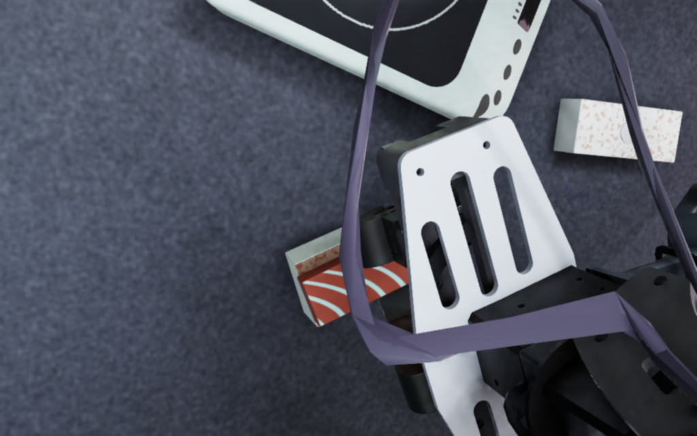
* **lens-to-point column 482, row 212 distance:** 0.244 m.
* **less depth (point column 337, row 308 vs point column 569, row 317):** Point column 569, row 317.
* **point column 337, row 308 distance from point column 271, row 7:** 0.143 m.
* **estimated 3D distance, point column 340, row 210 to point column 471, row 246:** 0.084 m.
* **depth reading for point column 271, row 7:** 0.320 m.
